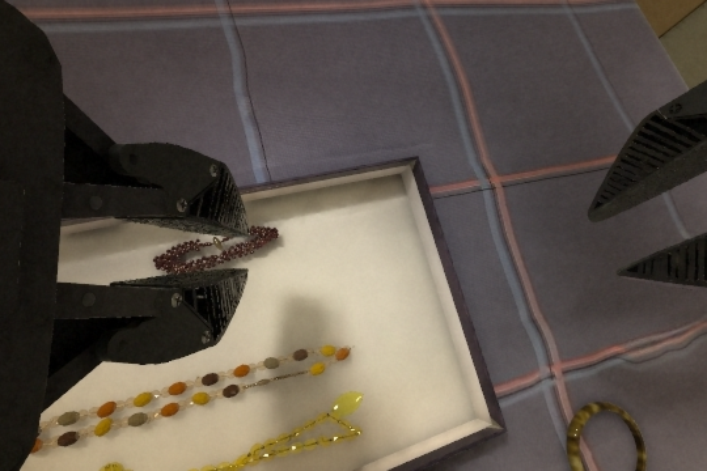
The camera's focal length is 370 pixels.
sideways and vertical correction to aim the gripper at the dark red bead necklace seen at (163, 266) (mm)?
65mm left; 8mm down
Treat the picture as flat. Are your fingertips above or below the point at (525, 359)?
above
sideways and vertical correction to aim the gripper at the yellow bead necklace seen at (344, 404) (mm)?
47mm right; 94mm down
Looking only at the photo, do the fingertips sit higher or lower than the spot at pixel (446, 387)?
higher
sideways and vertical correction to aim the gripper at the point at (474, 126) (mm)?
143mm right; 111mm up
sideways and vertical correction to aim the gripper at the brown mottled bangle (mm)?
207mm right; 118mm down
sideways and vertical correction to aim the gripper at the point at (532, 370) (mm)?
176mm right; 87mm down
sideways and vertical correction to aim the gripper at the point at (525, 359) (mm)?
172mm right; 78mm down
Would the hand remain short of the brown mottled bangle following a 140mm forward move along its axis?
no
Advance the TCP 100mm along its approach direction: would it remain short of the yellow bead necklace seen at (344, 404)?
no
